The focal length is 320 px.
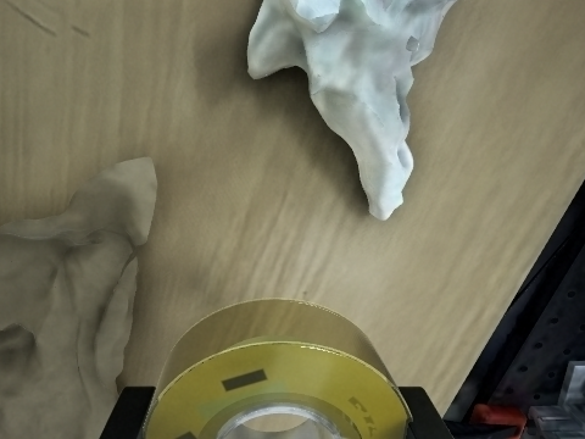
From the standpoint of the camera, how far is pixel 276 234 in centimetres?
14.9

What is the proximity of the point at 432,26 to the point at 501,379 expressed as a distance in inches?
12.57

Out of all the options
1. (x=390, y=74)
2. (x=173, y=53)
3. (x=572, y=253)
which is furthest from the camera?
(x=572, y=253)

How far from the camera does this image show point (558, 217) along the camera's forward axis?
16.2cm

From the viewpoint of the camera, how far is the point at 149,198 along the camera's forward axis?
0.112 meters

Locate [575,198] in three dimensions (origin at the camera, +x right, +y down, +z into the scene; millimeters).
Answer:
(212, -16, 271)

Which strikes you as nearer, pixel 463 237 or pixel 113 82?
pixel 113 82

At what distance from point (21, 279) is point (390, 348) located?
181 mm

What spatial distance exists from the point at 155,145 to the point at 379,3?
9.5 centimetres

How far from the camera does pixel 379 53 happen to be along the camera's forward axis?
9.8cm

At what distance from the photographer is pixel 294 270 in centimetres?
15.6

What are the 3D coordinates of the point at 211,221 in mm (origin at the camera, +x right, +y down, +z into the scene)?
(-38, 1, 144)

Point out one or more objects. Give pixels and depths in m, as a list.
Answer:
- white crumpled tissue (356,44): 0.094 m
- brown paper (29,326): 0.135 m

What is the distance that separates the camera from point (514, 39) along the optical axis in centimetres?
13.5

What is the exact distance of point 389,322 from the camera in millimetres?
171

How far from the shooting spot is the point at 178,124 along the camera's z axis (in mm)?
129

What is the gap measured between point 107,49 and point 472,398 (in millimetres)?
398

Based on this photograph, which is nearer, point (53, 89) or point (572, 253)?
point (53, 89)
